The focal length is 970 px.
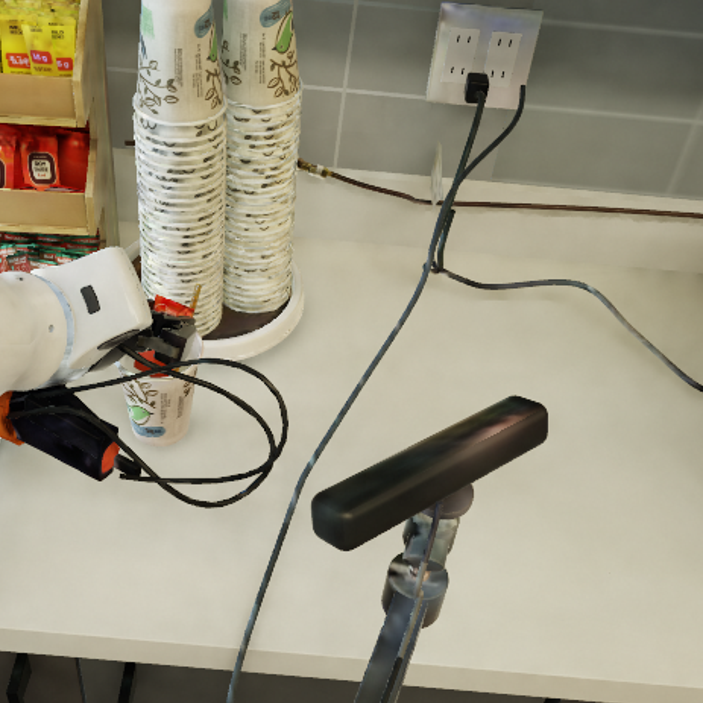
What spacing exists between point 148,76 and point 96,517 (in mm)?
413

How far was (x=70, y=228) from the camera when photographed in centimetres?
100.8

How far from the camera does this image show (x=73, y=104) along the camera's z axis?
0.911 metres

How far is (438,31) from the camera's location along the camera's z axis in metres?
1.085

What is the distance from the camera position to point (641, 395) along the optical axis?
1.119m

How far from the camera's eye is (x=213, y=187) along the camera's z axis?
951mm

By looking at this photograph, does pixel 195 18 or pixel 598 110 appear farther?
pixel 598 110

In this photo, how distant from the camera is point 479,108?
3.540 feet

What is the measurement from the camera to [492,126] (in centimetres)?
117.2

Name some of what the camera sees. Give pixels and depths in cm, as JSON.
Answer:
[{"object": "thin dark cable", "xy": [425, 272], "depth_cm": 95.9}]

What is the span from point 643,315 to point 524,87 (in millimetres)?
322

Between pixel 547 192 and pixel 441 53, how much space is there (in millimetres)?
230

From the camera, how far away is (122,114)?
3.819 feet

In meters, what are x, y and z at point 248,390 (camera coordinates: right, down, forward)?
(-0.113, 0.043, 1.057)

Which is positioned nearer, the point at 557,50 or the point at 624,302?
the point at 557,50

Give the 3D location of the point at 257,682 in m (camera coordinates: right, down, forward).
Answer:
(-0.089, 0.314, 0.918)

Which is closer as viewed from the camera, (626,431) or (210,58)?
(210,58)

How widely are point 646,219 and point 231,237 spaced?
53.9cm
